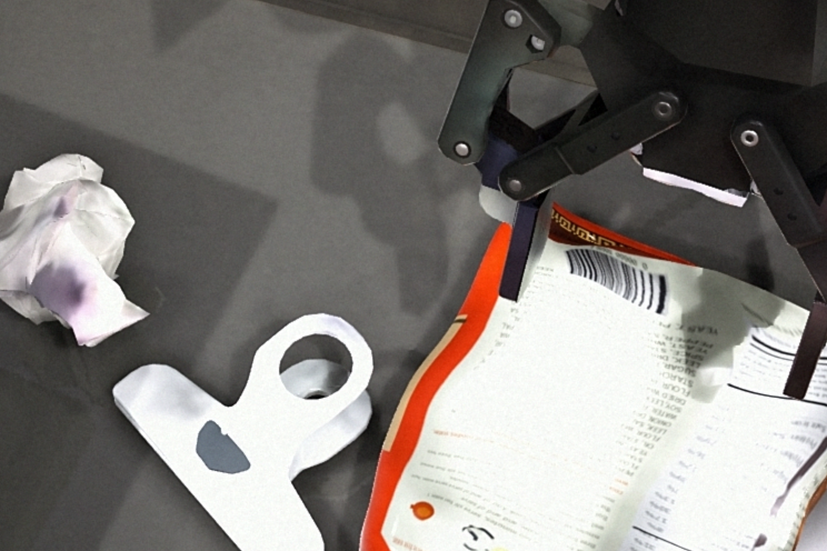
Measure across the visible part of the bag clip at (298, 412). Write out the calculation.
Physical size ≈ 7.8 cm
Endpoints: (198, 499), (371, 351)
Apparent size = √((371 - 198)² + (499 - 351)²) = 228 px
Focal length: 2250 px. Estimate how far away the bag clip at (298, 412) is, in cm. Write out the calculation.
Depth = focal length × physical size / apparent size = 2250 × 7.8 / 228 = 77.0 cm
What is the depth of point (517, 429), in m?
0.751
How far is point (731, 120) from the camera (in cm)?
62.9
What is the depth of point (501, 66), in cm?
64.1
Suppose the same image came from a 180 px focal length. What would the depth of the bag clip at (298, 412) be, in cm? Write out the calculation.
Depth = focal length × physical size / apparent size = 180 × 7.8 / 228 = 6.2 cm
